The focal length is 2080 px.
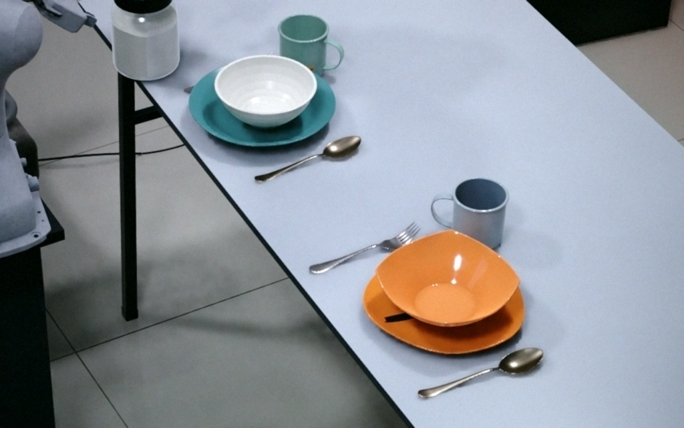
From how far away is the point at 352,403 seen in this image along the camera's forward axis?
13.343ft

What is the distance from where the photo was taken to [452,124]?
3.520 metres

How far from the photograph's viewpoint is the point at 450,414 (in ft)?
9.764

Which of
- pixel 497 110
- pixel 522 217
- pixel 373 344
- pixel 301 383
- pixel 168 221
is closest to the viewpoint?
pixel 373 344

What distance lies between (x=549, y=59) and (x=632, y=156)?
0.302m

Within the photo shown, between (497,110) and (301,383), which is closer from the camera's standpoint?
(497,110)

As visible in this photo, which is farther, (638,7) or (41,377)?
(638,7)

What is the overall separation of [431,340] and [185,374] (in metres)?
1.134

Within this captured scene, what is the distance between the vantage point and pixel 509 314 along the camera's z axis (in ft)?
10.265

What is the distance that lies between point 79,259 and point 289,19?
39.27 inches

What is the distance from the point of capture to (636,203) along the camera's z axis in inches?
132.51

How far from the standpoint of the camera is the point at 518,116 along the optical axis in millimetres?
3544

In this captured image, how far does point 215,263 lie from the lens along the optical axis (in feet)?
14.389

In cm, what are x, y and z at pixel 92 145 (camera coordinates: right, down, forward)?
(-56.2, -15.4, 469.3)

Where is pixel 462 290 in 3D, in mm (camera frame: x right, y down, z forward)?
(183, 116, 3168)

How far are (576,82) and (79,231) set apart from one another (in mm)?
1304

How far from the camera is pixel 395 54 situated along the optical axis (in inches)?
144.83
